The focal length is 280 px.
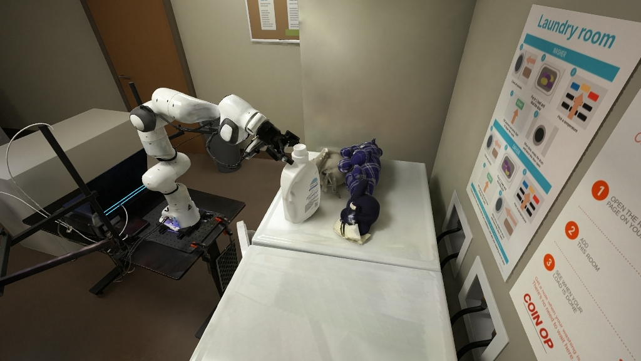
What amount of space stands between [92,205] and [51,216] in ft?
0.503

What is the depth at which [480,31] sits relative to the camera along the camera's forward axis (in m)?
1.072

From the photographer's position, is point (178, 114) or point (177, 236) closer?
point (178, 114)

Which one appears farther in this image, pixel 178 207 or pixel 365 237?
pixel 178 207

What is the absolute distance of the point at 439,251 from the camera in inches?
53.73

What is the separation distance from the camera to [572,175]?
1.788ft

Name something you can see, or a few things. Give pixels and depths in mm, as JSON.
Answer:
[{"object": "navy cloth", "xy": [363, 213], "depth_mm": 1034}, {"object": "blue plaid cloth", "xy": [369, 152], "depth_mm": 1253}, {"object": "white laundry detergent jug", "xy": [302, 189], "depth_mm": 1040}]

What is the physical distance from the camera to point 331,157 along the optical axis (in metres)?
1.342

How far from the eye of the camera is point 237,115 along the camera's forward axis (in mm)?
997

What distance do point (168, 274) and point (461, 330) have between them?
130.0cm

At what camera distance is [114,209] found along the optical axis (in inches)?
63.55

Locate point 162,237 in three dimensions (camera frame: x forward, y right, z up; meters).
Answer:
(1.564, -0.873, -0.313)

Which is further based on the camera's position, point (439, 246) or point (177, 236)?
point (177, 236)

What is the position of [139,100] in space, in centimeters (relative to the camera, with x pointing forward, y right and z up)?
(156.2, -100.0, 44.0)

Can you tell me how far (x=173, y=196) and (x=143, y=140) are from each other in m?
0.318

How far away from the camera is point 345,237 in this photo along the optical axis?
1034 mm

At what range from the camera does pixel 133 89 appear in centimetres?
152.5

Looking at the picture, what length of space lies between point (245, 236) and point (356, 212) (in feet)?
2.382
